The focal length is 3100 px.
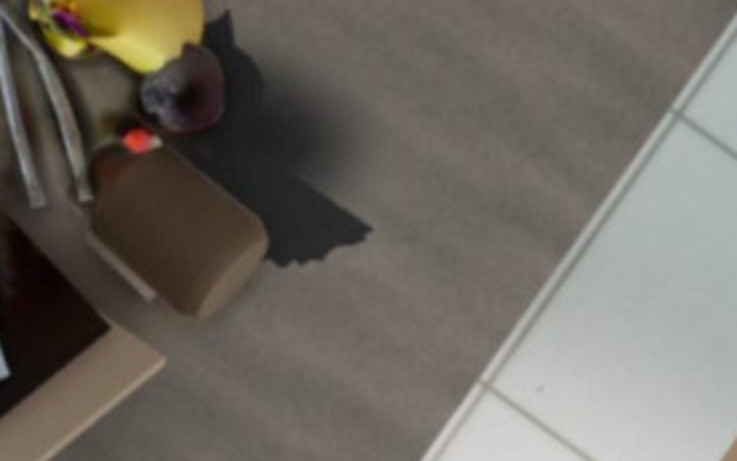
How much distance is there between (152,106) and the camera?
1.827m

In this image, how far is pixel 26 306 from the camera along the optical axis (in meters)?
1.766

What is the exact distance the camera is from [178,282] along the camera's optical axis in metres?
1.763

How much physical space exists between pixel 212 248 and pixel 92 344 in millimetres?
88

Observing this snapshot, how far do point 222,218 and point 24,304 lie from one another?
0.401 ft

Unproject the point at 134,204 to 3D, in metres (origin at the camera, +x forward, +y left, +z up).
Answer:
(1.767, 0.133, 0.015)

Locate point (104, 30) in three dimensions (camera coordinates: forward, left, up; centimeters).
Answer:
(182.7, 15.5, 11.7)

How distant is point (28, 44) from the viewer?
183.1 centimetres

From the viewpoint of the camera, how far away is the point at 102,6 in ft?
5.978

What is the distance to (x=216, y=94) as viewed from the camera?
6.020 feet

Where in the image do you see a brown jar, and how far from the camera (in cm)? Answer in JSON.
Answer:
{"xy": [184, 268], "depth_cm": 175.9}

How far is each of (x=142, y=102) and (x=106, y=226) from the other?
0.091 m

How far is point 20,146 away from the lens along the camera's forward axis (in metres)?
1.816

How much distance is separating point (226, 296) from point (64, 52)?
6.95 inches

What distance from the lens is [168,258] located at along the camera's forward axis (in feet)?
5.782
